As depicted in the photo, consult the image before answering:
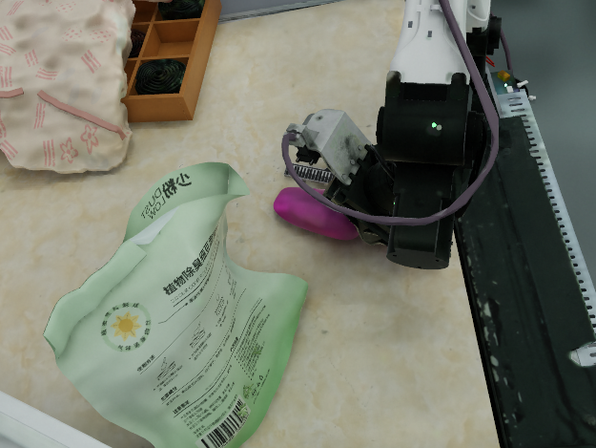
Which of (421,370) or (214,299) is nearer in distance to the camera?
(214,299)

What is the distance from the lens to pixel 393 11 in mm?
1038

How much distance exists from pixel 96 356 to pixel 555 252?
20.32 inches

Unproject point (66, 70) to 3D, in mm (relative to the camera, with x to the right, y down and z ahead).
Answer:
(-323, -214, 896)

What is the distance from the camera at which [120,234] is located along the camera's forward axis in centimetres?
86.5

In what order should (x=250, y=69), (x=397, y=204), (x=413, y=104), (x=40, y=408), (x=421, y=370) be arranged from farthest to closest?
(x=250, y=69)
(x=40, y=408)
(x=421, y=370)
(x=397, y=204)
(x=413, y=104)

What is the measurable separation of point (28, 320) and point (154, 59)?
433 millimetres

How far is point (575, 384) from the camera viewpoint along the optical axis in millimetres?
658

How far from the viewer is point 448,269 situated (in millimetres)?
756

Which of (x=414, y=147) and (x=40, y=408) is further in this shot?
(x=40, y=408)

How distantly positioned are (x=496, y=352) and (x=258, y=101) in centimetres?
50.4

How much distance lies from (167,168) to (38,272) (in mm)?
223

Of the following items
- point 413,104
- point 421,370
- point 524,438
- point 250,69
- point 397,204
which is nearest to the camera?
point 413,104

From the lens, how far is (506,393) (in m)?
0.66

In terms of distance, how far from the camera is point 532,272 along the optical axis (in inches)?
29.03

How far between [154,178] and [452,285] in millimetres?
441

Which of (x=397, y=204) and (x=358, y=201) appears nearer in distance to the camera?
(x=397, y=204)

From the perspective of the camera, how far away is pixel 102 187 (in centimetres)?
91.9

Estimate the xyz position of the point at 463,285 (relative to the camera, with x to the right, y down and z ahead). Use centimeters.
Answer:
(19.1, 7.0, 74.1)

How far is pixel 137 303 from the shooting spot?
595mm

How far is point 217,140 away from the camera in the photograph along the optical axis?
0.94 metres

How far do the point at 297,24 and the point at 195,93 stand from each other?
21.8cm

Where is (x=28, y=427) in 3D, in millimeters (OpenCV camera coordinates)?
(-240, 181, 572)
